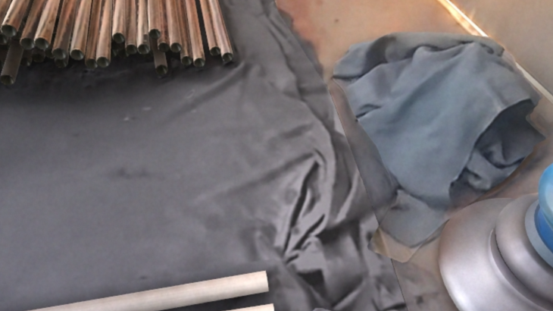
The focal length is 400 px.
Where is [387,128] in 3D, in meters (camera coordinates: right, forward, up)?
(0.093, 0.336, 0.023)

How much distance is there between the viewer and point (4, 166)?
1.104 ft

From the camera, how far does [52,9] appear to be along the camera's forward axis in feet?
1.30

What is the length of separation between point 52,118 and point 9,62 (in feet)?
0.27

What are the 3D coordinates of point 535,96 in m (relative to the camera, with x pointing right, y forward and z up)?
(0.215, 0.333, 0.049)

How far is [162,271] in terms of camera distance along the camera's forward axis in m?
0.27

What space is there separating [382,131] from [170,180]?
0.18 metres

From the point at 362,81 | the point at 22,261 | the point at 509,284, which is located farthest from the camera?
the point at 362,81

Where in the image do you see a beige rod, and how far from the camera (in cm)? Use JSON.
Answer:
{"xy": [167, 302], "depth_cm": 24.3}

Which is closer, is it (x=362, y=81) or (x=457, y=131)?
(x=457, y=131)

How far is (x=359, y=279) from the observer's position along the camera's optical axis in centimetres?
26.5

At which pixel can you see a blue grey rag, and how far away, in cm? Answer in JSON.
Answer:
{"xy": [430, 87], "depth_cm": 33.8}

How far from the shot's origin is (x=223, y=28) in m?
0.47

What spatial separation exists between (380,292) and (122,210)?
0.20 meters

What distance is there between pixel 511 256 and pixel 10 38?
498 mm

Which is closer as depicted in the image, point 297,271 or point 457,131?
point 297,271

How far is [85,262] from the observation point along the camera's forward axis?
0.901ft

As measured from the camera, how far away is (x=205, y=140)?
0.36 m

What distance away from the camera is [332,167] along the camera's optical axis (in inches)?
13.11
